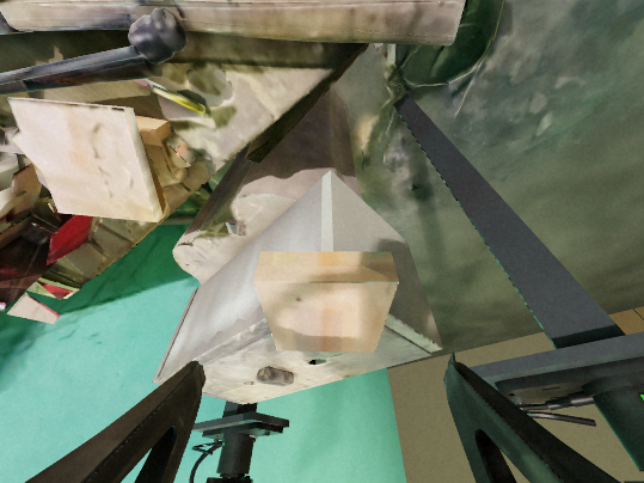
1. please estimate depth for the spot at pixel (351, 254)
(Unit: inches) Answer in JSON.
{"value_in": 5.3}
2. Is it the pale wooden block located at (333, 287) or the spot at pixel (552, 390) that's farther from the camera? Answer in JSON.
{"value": "spot at pixel (552, 390)"}
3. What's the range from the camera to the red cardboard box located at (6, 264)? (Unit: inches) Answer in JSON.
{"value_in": 9.8}
